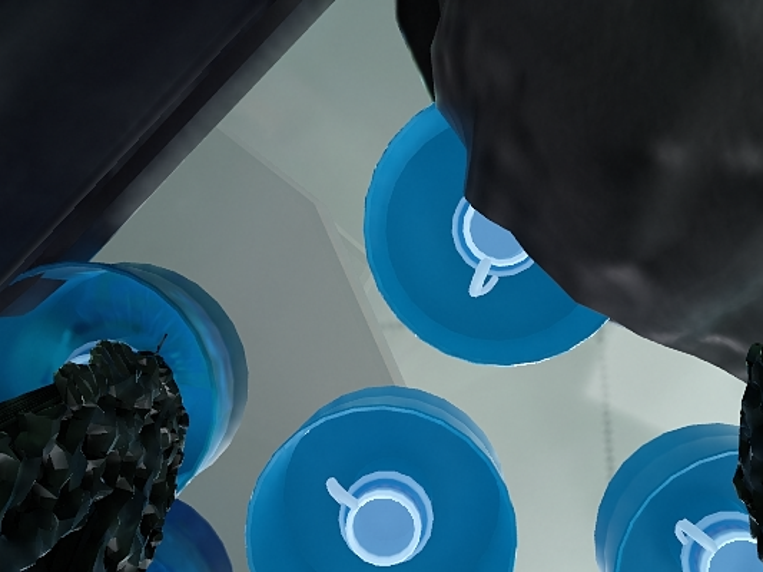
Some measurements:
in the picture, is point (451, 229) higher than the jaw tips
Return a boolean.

True

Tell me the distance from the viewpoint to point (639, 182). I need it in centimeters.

8.5 cm

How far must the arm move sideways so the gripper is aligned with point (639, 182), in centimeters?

Right by 2.4 cm

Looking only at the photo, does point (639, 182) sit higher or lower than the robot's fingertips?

Higher

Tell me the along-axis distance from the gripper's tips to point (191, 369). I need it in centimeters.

6.1 cm

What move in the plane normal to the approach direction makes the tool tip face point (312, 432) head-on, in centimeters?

Left by 3.3 cm; down by 5.5 cm

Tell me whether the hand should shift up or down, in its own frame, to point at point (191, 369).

Down

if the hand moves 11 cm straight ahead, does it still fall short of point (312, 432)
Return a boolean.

False

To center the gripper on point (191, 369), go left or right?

Left

